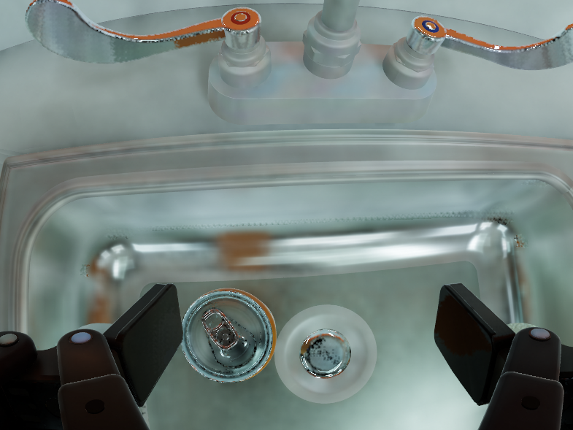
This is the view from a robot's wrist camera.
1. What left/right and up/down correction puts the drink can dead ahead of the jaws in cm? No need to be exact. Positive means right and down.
-5, +4
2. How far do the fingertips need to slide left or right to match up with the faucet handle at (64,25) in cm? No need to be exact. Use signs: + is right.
-11
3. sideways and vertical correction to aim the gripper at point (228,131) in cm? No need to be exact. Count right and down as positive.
-5, -6
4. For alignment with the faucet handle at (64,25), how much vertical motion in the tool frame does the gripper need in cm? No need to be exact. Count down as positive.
-11
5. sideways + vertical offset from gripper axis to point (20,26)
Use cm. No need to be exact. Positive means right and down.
-25, -18
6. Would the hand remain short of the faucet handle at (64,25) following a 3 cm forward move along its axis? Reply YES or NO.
NO
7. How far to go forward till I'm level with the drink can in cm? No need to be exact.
6
